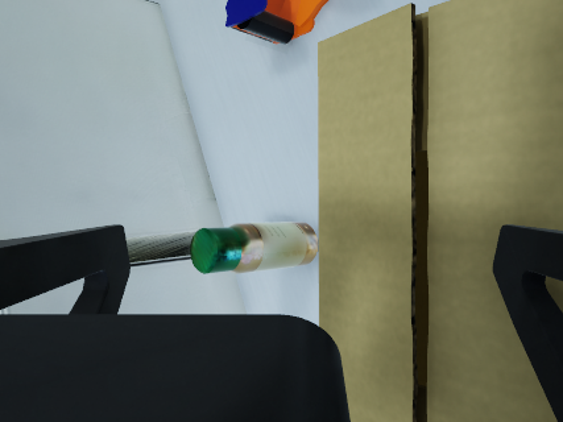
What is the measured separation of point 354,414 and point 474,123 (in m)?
0.125

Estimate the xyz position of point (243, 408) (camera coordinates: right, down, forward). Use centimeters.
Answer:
(-0.3, 1.3, 3.1)

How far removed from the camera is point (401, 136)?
0.166 meters

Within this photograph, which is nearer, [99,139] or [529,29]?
[529,29]

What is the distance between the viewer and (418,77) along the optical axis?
0.562 ft

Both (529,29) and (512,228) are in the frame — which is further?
(529,29)

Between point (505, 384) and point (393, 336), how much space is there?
40mm

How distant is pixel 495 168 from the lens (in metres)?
0.149

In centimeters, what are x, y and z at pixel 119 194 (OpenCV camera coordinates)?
(-14.1, -1.4, 39.6)

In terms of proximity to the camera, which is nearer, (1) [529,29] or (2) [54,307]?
(1) [529,29]

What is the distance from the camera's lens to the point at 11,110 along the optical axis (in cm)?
36.7

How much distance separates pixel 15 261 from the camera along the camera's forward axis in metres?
0.075

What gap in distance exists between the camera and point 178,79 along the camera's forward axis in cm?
50.1

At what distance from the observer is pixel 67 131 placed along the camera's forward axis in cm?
39.0

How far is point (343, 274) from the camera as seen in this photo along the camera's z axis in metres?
0.191

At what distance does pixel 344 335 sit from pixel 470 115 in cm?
10.1

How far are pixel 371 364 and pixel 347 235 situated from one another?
0.172 feet
